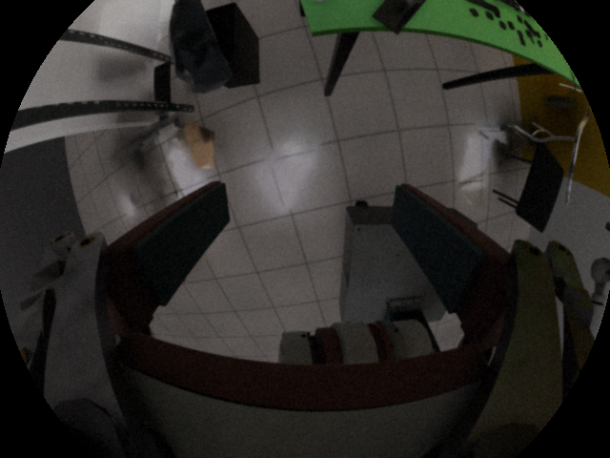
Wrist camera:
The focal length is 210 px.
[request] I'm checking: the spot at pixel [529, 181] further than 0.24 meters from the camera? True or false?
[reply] true
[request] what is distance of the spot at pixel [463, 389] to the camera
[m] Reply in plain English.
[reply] Roughly 0.013 meters.
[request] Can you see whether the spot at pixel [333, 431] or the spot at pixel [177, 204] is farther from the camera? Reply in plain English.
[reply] The spot at pixel [177, 204] is further.
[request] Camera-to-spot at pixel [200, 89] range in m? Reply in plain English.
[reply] That's 0.515 meters.
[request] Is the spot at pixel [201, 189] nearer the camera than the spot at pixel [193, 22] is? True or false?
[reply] true
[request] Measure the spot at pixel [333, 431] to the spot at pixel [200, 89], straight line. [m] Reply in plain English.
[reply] 0.753 meters or so.
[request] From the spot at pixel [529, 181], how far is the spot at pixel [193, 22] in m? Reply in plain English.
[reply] Straight line: 1.415 meters.
